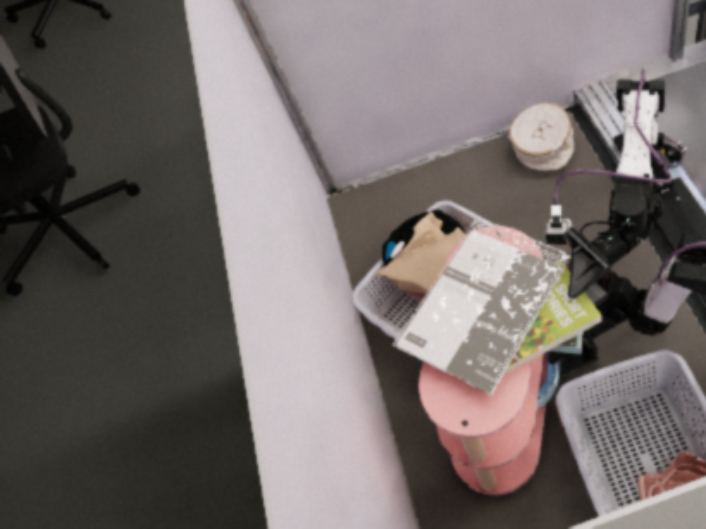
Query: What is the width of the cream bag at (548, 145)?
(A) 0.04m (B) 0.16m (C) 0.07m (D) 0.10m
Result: (B) 0.16m
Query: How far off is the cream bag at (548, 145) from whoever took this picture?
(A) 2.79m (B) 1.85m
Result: (B) 1.85m
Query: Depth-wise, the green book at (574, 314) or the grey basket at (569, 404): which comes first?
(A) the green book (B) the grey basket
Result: (A) the green book
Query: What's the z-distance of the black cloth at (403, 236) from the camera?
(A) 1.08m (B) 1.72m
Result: (B) 1.72m
